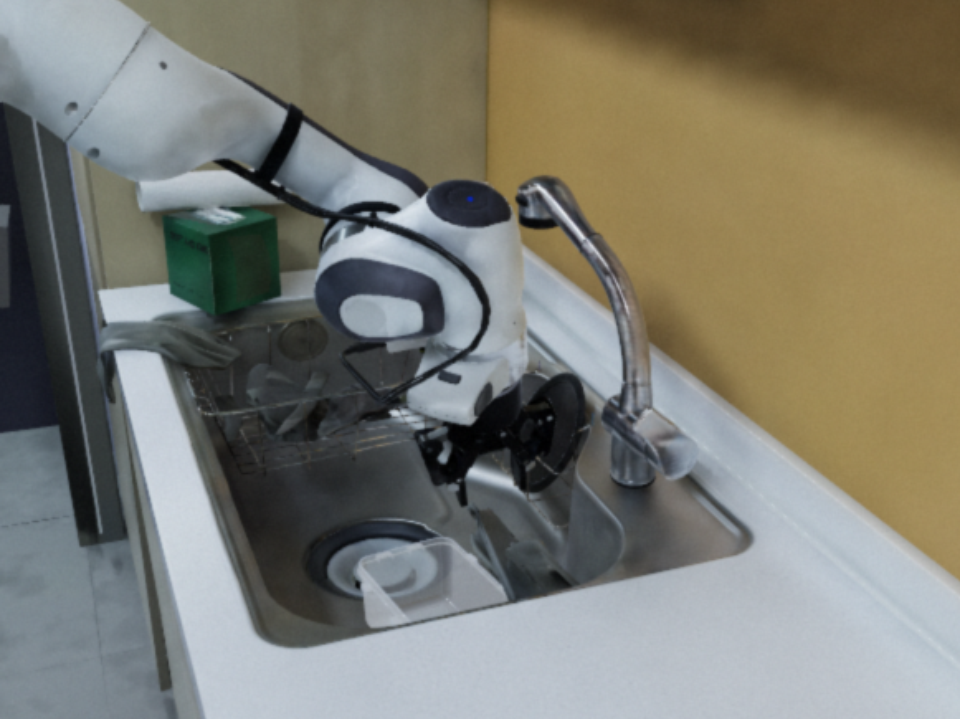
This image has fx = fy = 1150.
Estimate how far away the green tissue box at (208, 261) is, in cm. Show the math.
Real span: about 16.4 cm
Endpoints: (167, 264), (279, 257)
Apparent span = sqrt((279 - 167)^2 + (264 - 257)^2) = 112 px
Distance from the camera = focal length * real span / apparent span = 1150 * 16.4 / 112 = 168.4 cm
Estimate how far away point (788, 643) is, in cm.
99.9
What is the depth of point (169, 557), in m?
1.087
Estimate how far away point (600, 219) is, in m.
1.519
